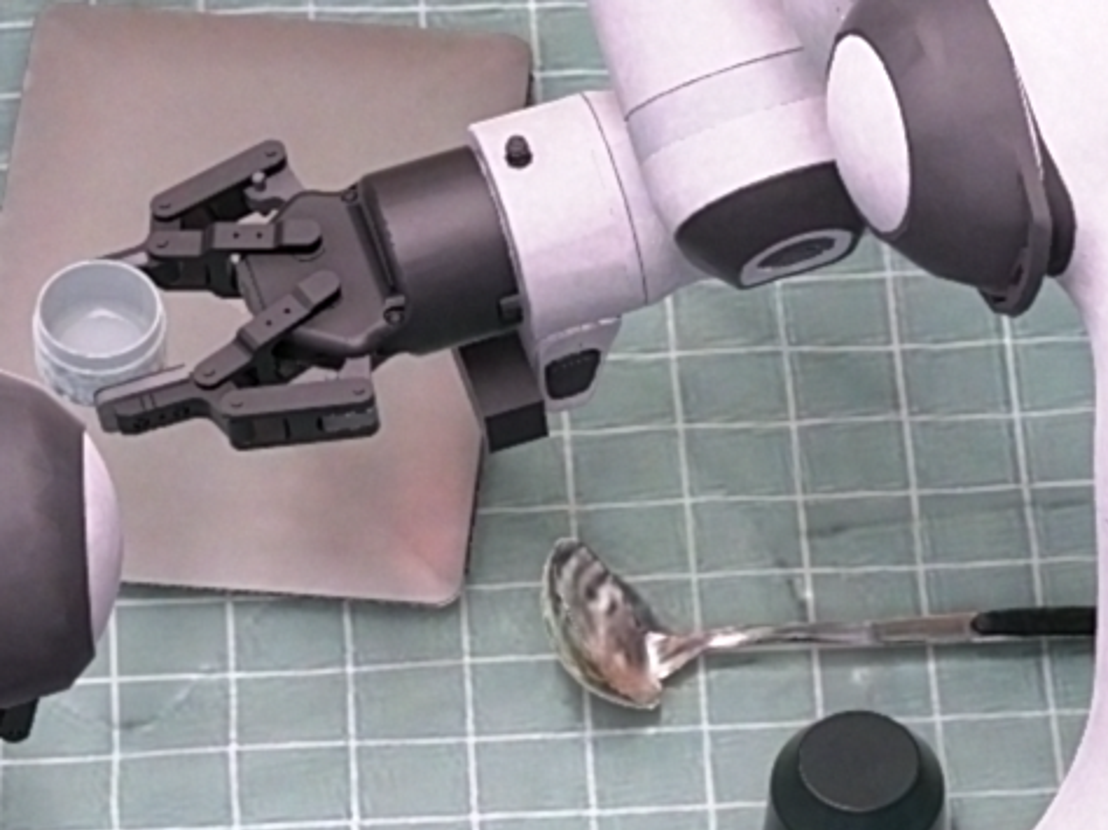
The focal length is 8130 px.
(1) What is the depth value of the silver ladle seen at (x=576, y=625)?
Solution: 3.32 m.
(2) Please work out how wide the small open jar seen at (x=94, y=316) is.
Solution: 0.05 m.
(3) What's the camera's distance to the small open jar seen at (x=94, y=316)?
Solution: 3.18 m.
